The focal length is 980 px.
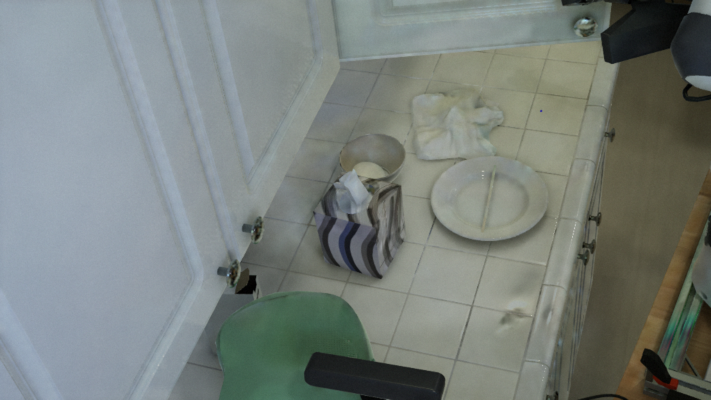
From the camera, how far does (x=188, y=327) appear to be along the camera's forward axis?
3.341 ft

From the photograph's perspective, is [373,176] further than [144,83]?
Yes

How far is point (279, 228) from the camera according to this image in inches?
71.71

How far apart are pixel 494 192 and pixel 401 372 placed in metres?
0.680

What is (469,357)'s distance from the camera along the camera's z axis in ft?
5.185

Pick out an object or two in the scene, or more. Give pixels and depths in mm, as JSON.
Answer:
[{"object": "striped tissue box", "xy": [364, 234], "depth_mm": 1649}, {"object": "cream-white bowl", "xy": [360, 148], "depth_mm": 1889}, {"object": "crumpled white cloth", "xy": [462, 130], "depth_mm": 1929}, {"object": "cabinet door", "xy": [244, 49], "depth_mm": 1035}, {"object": "white tissue", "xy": [357, 187], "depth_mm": 1649}]

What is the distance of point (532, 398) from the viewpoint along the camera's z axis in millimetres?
1515

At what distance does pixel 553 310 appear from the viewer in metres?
1.625

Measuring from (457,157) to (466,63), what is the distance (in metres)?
0.289

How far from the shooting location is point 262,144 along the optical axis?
1.122m

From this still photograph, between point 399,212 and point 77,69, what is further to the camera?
point 399,212

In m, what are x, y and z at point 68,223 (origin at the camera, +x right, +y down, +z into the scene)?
(-0.227, 0.018, 0.776)

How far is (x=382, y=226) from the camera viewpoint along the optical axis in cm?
166.4

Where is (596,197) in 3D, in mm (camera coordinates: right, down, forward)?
(545, -6, 2229)

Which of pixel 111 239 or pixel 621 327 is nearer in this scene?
pixel 111 239

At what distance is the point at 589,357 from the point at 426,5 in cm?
160.0

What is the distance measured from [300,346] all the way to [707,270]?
0.685 meters

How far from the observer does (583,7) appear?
51.41 inches
